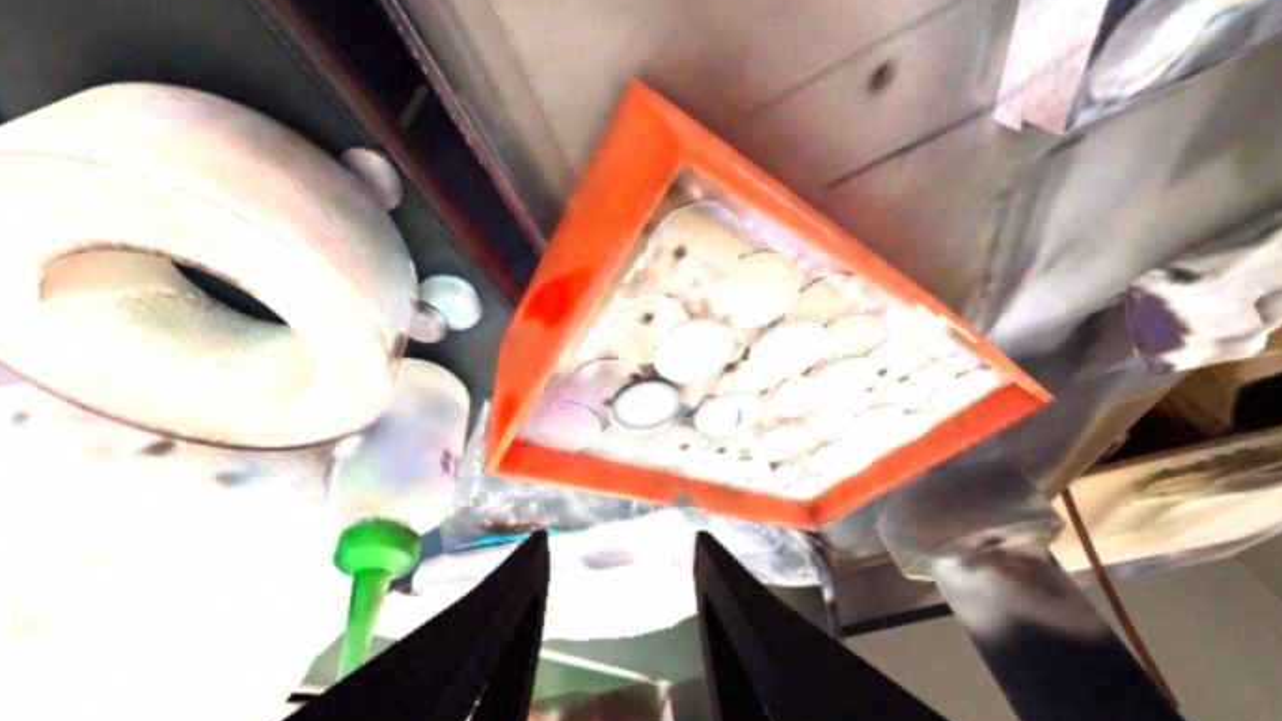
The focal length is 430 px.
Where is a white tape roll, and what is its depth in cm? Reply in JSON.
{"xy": [38, 284], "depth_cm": 12.9}
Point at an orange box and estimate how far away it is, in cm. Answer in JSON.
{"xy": [630, 183], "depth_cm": 9.9}
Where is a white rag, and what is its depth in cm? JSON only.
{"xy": [1269, 261], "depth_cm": 19.2}
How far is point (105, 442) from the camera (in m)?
0.171
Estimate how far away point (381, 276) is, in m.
0.164
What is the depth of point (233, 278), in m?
0.134
